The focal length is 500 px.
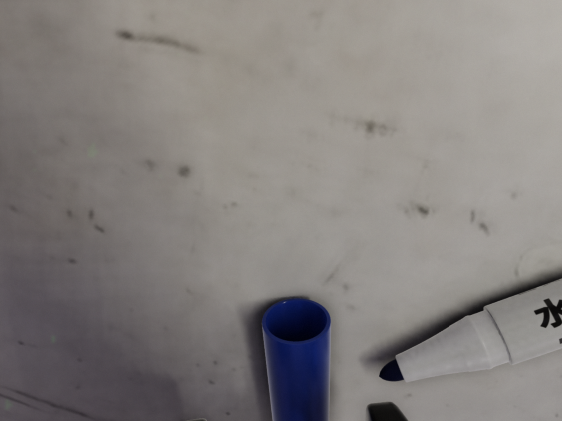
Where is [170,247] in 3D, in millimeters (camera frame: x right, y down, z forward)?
(-22, 7, 100)

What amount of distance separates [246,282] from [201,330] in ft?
0.054

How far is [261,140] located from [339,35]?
22mm

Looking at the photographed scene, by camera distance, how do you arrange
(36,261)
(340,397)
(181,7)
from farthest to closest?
(340,397), (36,261), (181,7)

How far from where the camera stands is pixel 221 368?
11.7cm

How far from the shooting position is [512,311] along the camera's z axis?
103mm

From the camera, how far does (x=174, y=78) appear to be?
84 millimetres

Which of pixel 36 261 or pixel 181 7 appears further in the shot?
pixel 36 261

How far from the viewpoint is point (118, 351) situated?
11.3cm

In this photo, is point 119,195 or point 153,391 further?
point 153,391

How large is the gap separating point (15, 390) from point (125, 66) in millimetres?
83

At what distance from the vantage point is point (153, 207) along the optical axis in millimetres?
96

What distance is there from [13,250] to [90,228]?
0.016m

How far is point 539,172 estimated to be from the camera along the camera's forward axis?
0.318 feet

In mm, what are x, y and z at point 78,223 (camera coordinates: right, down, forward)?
(-39, 3, 97)

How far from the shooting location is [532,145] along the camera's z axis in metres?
0.094

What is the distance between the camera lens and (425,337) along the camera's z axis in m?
0.116
